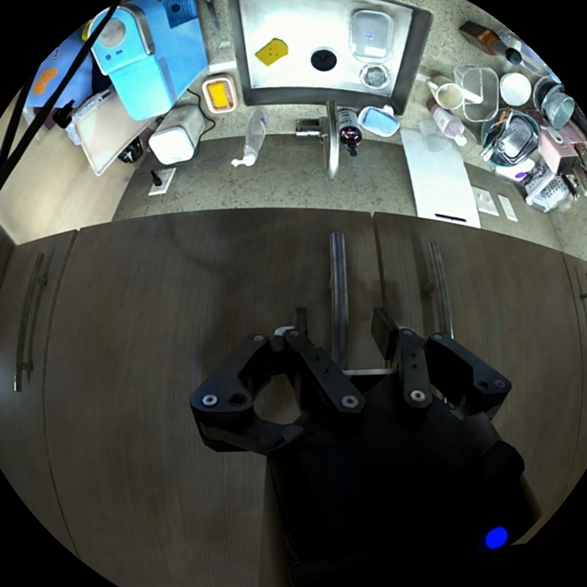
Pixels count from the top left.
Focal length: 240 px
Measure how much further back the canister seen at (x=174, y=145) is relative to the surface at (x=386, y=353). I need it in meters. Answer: roughly 0.402 m
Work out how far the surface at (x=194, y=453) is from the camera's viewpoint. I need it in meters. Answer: roughly 0.159 m
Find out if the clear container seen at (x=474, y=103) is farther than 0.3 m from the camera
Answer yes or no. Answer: yes
